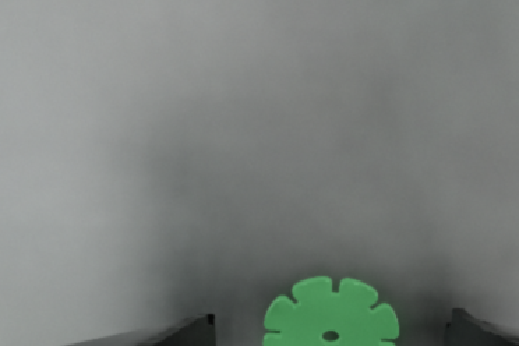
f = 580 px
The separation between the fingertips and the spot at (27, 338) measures 0.08m.
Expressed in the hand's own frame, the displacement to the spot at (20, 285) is 0.07m left, 0.01m up and 0.01m forward.
